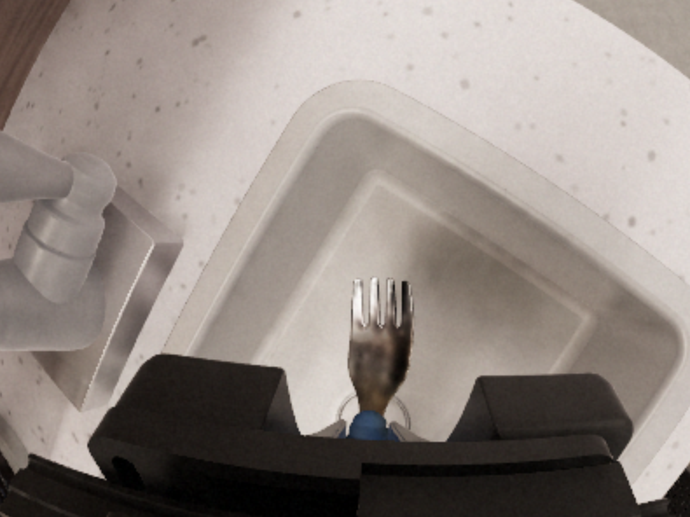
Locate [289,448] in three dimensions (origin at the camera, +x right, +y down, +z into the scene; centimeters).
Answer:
(-0.6, 1.9, 4.0)

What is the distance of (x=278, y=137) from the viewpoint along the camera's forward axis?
15.1 centimetres

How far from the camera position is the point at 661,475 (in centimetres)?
12.0

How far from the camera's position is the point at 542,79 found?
0.129 meters

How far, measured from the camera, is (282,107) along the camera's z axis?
150 millimetres

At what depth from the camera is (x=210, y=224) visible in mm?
157

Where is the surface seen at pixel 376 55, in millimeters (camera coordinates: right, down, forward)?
(11, -74, 142)

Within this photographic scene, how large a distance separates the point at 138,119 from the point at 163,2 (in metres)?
0.060

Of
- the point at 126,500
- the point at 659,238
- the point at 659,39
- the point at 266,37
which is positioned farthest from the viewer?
the point at 659,39

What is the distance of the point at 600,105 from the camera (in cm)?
12.5

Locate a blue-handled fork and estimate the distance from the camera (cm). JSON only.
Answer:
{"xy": [390, 360], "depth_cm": 15.8}

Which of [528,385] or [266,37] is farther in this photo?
[266,37]

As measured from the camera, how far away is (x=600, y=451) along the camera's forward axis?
0.122 feet

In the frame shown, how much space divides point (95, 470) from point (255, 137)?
18.6 centimetres

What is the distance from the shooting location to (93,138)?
0.172 metres

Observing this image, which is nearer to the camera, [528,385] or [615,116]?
[528,385]

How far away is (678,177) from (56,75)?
293 millimetres

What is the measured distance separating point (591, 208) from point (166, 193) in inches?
6.31
